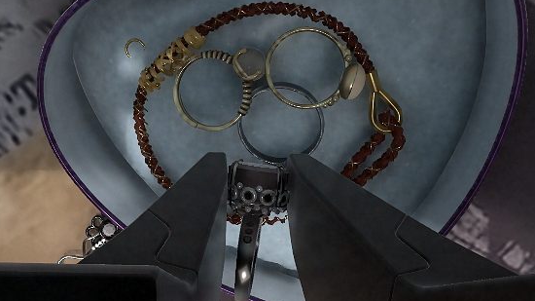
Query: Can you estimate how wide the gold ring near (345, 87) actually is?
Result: about 20 millimetres
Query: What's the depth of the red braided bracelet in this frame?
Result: about 118 millimetres
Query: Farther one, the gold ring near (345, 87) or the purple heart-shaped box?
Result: the purple heart-shaped box
